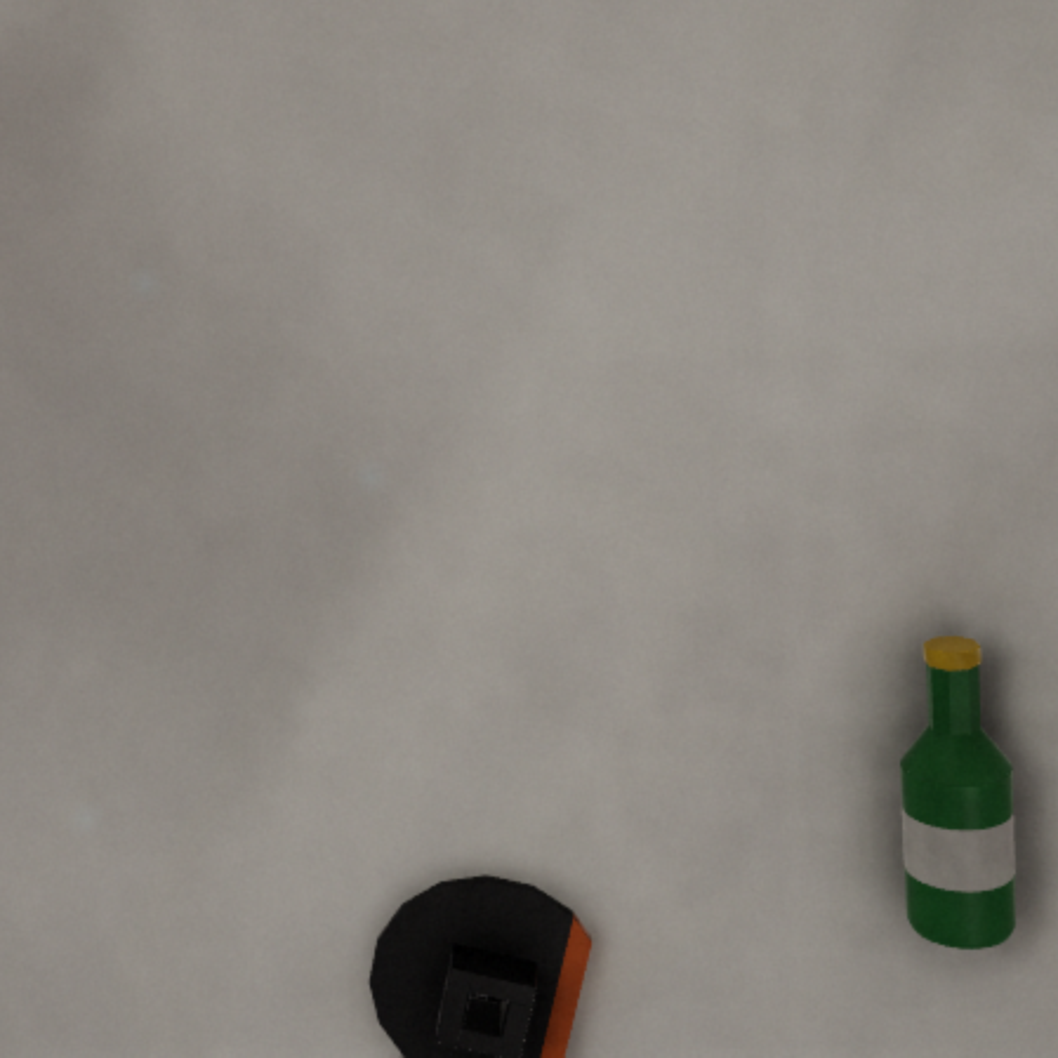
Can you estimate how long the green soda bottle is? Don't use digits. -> Seven centimetres.
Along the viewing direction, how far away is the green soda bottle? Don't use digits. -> Thirty centimetres.
